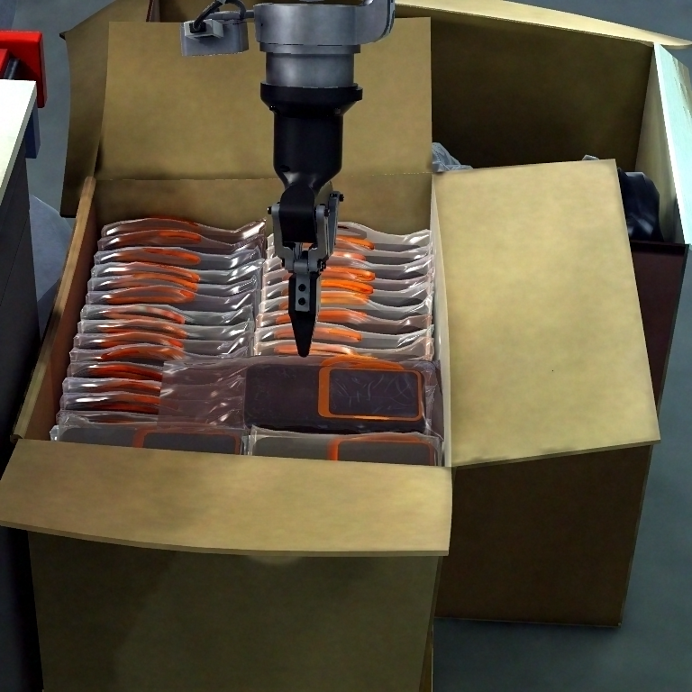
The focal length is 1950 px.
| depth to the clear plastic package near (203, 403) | 1.54 meters |
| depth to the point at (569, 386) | 1.50 meters |
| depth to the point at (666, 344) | 1.88 meters |
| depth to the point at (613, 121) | 2.15 meters |
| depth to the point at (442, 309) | 1.63 meters |
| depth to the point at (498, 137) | 2.18 meters |
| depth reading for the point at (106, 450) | 1.44 meters |
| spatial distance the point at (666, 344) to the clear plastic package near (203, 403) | 0.54 meters |
